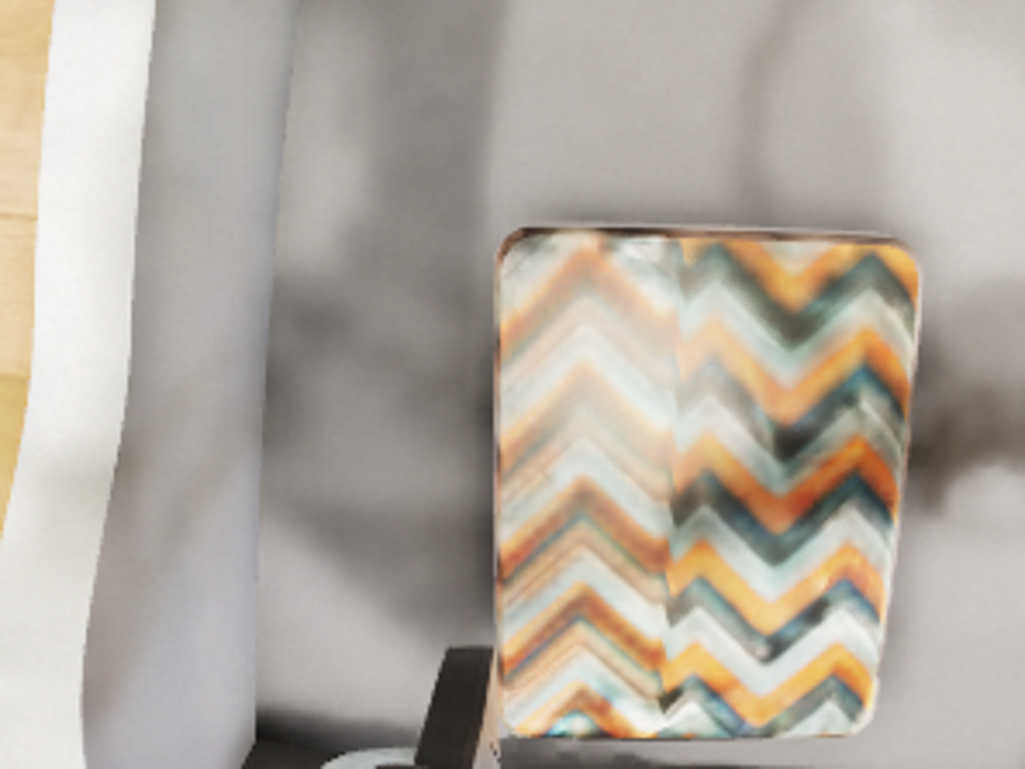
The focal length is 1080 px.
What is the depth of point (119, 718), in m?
0.149
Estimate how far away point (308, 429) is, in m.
0.218
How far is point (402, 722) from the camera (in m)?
0.236
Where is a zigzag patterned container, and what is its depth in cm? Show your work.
Pixel: (729, 515)
Opposite edges: (493, 481), (904, 481)
Span in pixels = 904 - 493 = 411 px
Actual span: about 8.0 cm
Depth = focal length * actual span / span in pixels = 1080 * 8.0 / 411 = 21.0 cm
